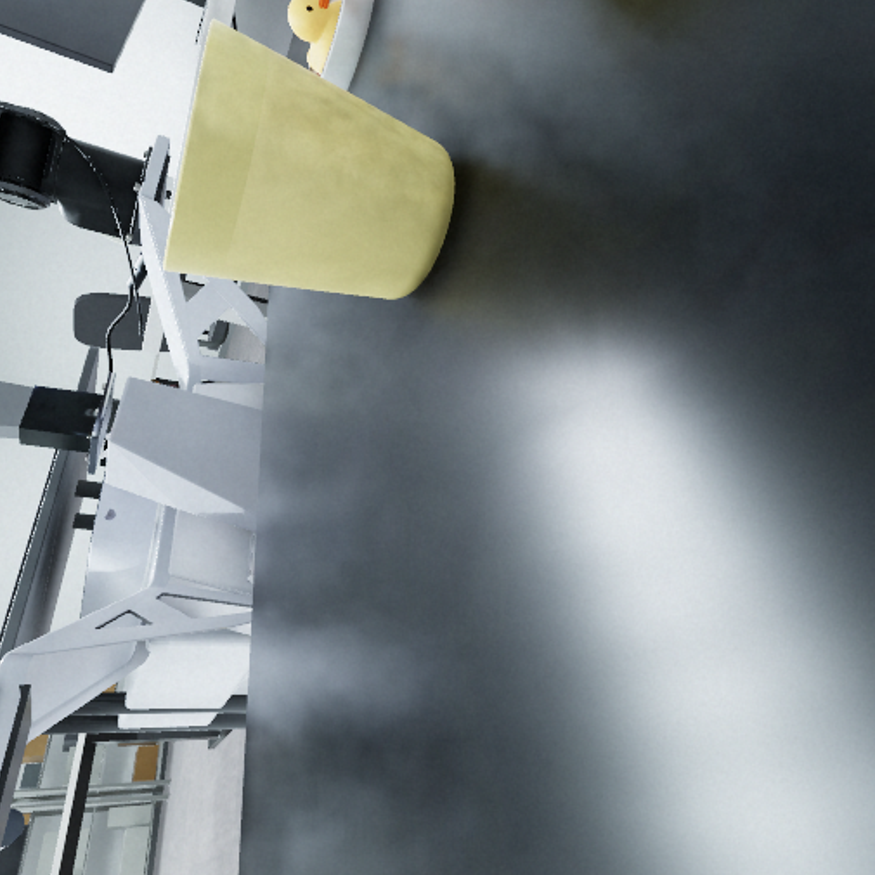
Operator: Tell me how wide the yellow cup located at (269,184) is.
Robot: approximately 3.2 in
